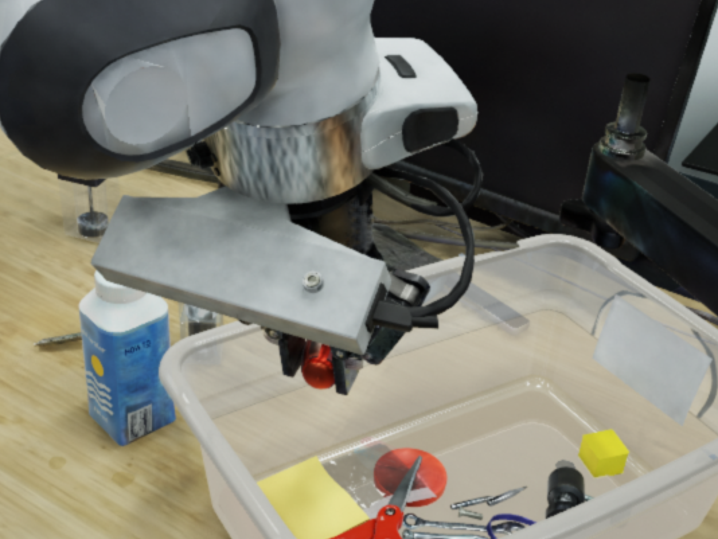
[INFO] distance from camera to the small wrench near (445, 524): 76.6 centimeters
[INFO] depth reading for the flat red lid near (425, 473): 80.0 centimeters
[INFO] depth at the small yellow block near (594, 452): 81.6 centimeters
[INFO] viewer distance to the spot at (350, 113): 44.8 centimeters
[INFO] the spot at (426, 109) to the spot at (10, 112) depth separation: 11.5 centimeters
